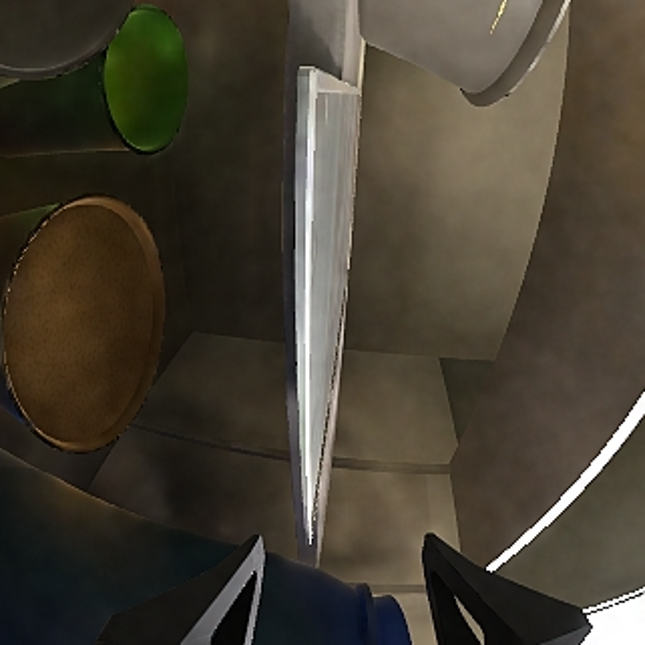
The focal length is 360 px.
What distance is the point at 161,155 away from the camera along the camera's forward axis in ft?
4.16

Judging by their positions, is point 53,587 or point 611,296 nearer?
point 53,587

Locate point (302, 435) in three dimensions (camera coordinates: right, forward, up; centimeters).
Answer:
(-0.9, 15.7, -5.1)

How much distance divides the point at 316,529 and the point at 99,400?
1.805 feet

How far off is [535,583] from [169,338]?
5.766 ft

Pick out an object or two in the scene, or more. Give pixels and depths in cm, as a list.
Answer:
- flat metal plate (304, 230): 9.8 cm

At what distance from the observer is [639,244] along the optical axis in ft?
1.10

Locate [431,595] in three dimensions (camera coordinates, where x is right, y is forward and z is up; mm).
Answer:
(38, 101, -102)

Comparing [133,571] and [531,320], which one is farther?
[531,320]

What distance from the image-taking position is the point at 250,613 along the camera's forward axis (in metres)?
0.09

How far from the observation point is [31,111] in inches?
15.97

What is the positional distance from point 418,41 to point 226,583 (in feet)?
1.36

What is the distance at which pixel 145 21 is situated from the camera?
433 millimetres

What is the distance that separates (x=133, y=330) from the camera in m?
0.83

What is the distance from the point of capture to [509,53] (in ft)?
0.72

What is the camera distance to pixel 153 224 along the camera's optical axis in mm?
1322

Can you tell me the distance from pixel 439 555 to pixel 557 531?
4.146 ft

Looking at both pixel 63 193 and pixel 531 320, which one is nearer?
pixel 531 320
